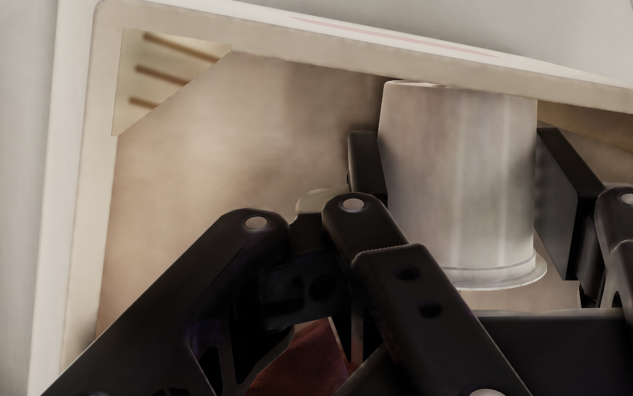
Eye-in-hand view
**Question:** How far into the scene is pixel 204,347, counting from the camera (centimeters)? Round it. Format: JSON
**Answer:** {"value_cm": 10}

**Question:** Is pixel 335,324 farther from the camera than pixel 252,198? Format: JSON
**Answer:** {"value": false}

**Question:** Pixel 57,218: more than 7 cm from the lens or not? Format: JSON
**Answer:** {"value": true}

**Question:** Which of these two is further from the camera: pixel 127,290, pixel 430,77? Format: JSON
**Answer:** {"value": "pixel 127,290"}

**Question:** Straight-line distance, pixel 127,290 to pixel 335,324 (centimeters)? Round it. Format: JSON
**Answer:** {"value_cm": 6}

